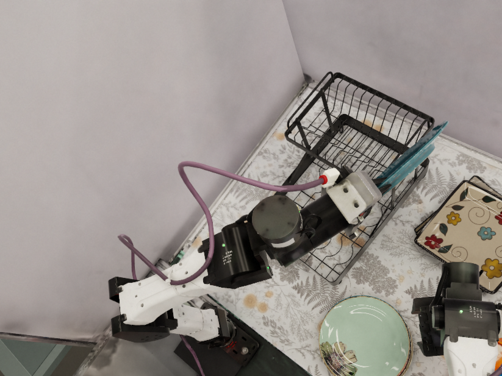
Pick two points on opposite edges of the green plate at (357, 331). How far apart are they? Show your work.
Physical size ≈ 20.1 cm
Opposite edges: (318, 342), (409, 342)
Size in the image = 409 - 318 = 91 px
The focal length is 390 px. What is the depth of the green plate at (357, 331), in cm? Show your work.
Distance from the camera = focal length × physical size / size in the image = 390 × 20.1 / 91 = 86.1 cm
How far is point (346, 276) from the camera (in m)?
1.022
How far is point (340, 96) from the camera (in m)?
1.232
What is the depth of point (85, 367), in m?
1.137
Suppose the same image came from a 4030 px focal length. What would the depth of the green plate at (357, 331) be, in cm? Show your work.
Distance from the camera = focal length × physical size / size in the image = 4030 × 20.1 / 91 = 890.1 cm
